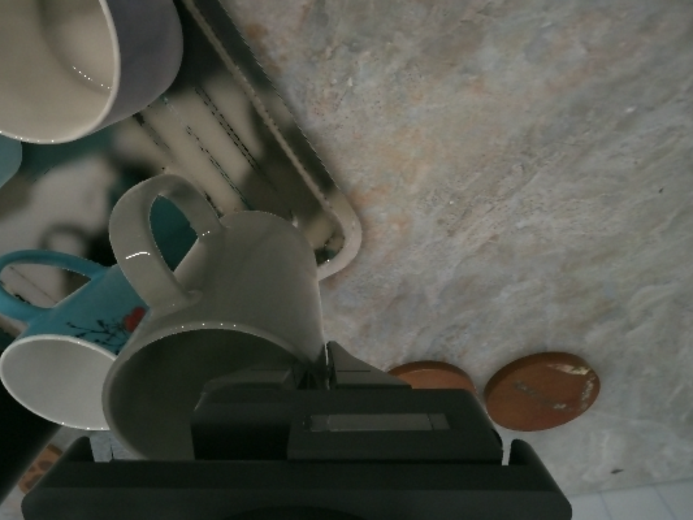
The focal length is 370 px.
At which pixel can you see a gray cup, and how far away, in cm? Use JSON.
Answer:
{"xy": [274, 300], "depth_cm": 13.6}

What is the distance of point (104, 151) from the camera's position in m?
0.242

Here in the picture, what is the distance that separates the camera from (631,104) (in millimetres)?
244

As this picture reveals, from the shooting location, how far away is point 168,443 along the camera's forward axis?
0.489ft

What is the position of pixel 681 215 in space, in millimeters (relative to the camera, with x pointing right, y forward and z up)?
(251, 288, 34)

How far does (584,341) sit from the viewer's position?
35.4cm

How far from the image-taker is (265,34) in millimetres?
214

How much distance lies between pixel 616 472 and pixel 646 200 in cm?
38.7

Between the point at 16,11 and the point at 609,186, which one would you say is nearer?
the point at 16,11

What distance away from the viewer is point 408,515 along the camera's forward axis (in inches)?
2.71

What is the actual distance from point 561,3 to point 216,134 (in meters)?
0.217

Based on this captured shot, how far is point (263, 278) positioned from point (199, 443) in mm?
68

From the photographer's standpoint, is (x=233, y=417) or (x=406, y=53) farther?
(x=406, y=53)

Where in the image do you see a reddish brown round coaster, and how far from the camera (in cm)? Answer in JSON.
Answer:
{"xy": [545, 398], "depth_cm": 37.8}

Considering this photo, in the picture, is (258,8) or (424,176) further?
(424,176)

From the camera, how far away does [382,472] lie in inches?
2.78

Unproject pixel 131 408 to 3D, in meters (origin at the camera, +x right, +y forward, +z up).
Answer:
(-0.083, 0.140, -0.057)

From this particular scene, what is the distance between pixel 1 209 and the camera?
0.857ft

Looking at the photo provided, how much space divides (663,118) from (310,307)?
266 mm
